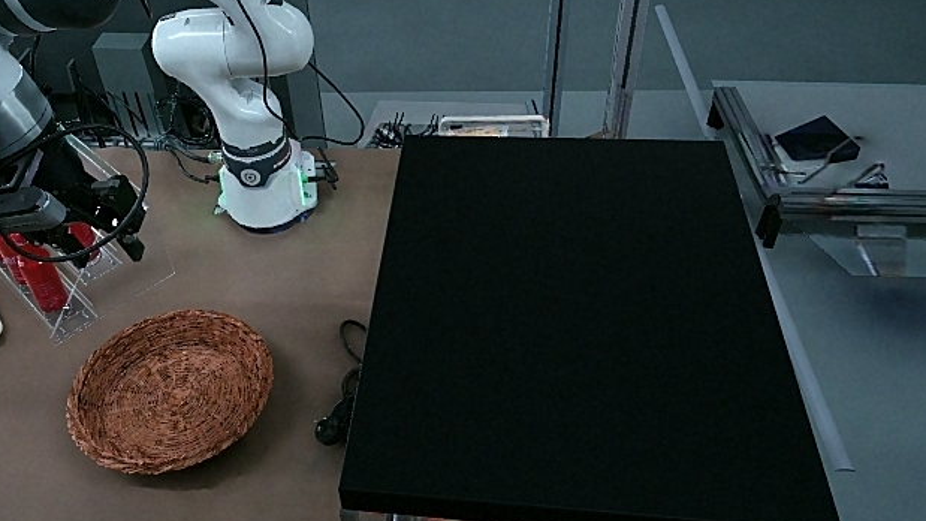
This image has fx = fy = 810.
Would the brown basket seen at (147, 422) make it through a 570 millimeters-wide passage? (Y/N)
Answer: Y
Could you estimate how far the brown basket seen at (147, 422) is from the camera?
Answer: about 1166 millimeters
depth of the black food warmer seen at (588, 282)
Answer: about 746 millimeters
